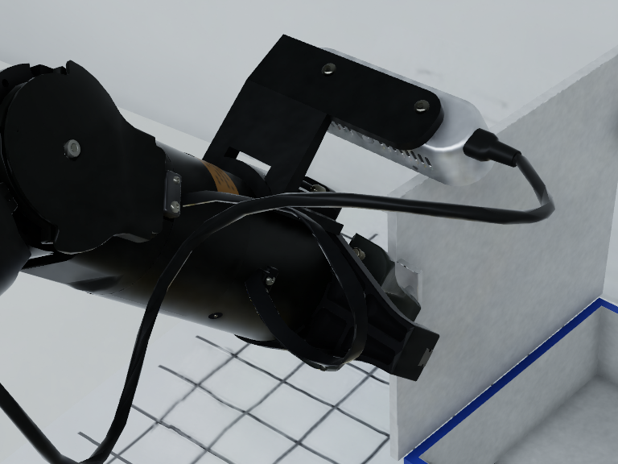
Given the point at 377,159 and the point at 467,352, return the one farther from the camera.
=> the point at 377,159
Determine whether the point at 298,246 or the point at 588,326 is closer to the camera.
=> the point at 298,246
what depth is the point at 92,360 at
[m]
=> 0.911 meters
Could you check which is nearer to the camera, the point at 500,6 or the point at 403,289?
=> the point at 403,289
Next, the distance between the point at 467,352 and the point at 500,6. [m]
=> 0.310 meters
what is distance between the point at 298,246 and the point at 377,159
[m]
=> 0.581 meters
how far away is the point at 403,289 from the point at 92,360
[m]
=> 0.441 meters
